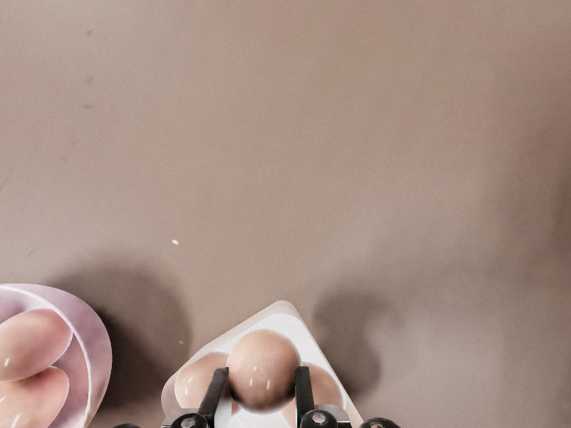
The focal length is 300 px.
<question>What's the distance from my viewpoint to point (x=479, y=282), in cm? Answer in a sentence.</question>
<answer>Point (x=479, y=282) appears at a camera distance of 22.5 centimeters.</answer>
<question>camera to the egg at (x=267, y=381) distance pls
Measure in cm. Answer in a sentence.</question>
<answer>Seen from the camera, the egg at (x=267, y=381) lies at a depth of 13.2 centimeters.</answer>
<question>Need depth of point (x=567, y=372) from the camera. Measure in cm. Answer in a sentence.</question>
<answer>The camera is separated from point (x=567, y=372) by 22.3 centimeters.</answer>
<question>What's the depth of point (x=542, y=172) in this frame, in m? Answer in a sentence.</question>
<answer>From the lens, point (x=542, y=172) is about 0.228 meters away.</answer>
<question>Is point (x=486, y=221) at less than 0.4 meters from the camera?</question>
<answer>Yes.</answer>
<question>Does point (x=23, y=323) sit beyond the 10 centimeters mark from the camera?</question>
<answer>Yes.</answer>
